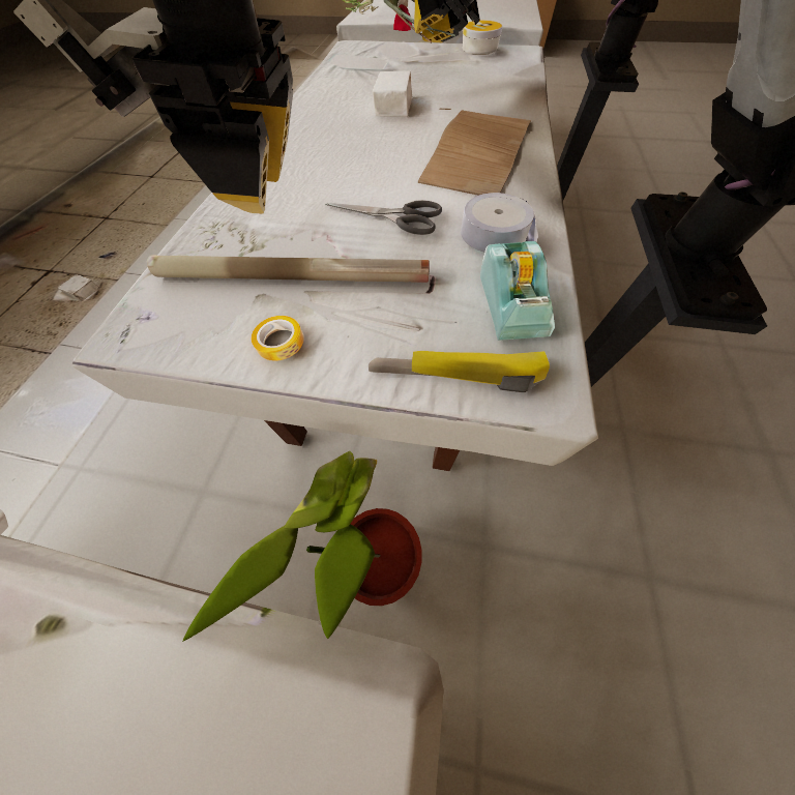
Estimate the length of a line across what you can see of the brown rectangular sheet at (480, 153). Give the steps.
Physical size ≈ 12.5 cm
Endpoints: (441, 138), (512, 166)
Apparent size = √((512 - 441)² + (166 - 138)²) = 76 px
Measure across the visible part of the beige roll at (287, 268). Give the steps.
Physical size ≈ 32.0 cm
Endpoints: (147, 266), (429, 271)
Apparent size = √((429 - 147)² + (271 - 266)²) = 282 px
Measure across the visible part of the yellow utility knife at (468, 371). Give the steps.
Physical size ≈ 16.0 cm
Endpoints: (368, 371), (548, 371)
Apparent size = 548 - 368 = 180 px
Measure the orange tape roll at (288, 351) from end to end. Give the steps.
Physical size ≈ 4.7 cm
Endpoints: (255, 349), (300, 327)
Apparent size = √((300 - 255)² + (349 - 327)²) = 50 px
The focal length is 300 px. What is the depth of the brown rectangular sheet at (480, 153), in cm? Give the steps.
Depth = focal length · physical size / apparent size = 300 · 12.5 / 76 = 49.3 cm
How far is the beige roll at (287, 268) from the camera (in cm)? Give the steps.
Depth = focal length · physical size / apparent size = 300 · 32.0 / 282 = 34.0 cm
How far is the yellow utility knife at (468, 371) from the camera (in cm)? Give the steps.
Depth = focal length · physical size / apparent size = 300 · 16.0 / 180 = 26.7 cm
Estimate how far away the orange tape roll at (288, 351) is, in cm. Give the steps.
Depth = focal length · physical size / apparent size = 300 · 4.7 / 50 = 28.2 cm
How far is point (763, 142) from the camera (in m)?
0.227
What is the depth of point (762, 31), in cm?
19.3
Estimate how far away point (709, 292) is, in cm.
30.1
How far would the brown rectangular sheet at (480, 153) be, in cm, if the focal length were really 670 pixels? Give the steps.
Depth = focal length · physical size / apparent size = 670 · 12.5 / 76 = 110.2 cm
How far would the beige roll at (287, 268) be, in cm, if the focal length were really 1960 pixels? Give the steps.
Depth = focal length · physical size / apparent size = 1960 · 32.0 / 282 = 222.4 cm
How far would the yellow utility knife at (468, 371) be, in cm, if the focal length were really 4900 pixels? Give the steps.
Depth = focal length · physical size / apparent size = 4900 · 16.0 / 180 = 435.6 cm
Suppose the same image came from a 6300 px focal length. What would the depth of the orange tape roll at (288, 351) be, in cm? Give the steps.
Depth = focal length · physical size / apparent size = 6300 · 4.7 / 50 = 592.2 cm
